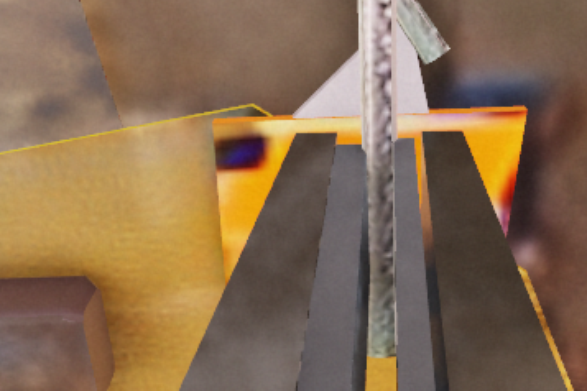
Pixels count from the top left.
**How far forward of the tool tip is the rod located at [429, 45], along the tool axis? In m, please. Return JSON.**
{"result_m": 0.027}

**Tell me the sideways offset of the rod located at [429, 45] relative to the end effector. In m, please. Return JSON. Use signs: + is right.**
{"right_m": 0.006}

